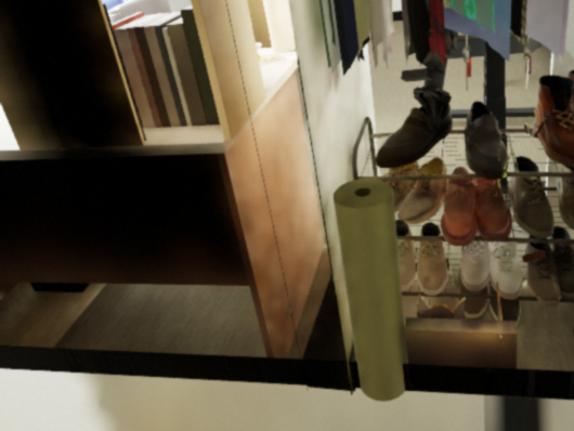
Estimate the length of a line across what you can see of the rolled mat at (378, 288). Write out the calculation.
Actual size ≈ 13.6 cm
Edges: (346, 293), (401, 286)
Size in the image = √((401 - 346)² + (293 - 286)²) = 55 px
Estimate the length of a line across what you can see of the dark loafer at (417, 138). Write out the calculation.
Actual size ≈ 11.0 cm
Edges: (403, 122), (427, 151)
Size in the image = √((427 - 403)² + (151 - 122)²) = 38 px
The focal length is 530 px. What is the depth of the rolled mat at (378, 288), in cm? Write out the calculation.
Depth = focal length × actual size / size in the image = 530 × 13.6 / 55 = 131.1 cm
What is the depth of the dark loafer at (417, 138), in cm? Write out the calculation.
Depth = focal length × actual size / size in the image = 530 × 11.0 / 38 = 153.4 cm
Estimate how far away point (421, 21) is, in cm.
108.4
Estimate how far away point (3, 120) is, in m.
1.55
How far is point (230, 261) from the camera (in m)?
1.39
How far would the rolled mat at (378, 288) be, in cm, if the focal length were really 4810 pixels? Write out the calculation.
Depth = focal length × actual size / size in the image = 4810 × 13.6 / 55 = 1189.4 cm
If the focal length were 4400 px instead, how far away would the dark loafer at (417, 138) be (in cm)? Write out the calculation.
Depth = focal length × actual size / size in the image = 4400 × 11.0 / 38 = 1273.7 cm
